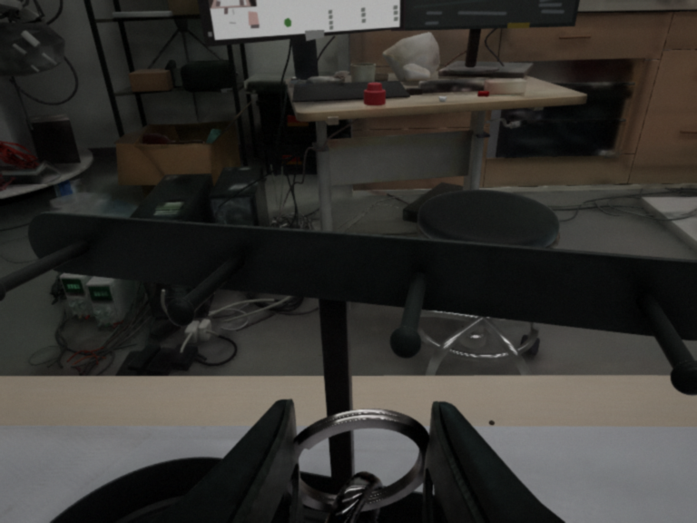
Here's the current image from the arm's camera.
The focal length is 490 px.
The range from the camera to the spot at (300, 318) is 154.6 cm.
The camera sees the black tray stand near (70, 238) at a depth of 18.7 cm.
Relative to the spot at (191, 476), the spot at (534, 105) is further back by 108.4 cm.
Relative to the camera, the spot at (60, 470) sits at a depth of 31.4 cm.
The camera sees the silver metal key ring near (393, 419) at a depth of 8.6 cm.
